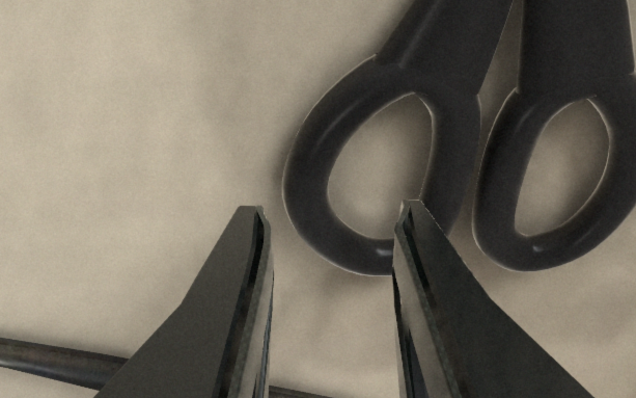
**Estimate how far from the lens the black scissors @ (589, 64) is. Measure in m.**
0.125 metres

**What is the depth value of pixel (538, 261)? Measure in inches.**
6.4 inches

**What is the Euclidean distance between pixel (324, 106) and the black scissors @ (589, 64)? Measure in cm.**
4.5 centimetres

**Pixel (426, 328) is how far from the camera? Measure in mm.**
95 millimetres

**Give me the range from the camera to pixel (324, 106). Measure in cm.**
12.9 centimetres

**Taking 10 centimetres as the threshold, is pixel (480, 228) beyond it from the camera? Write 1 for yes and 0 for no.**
1

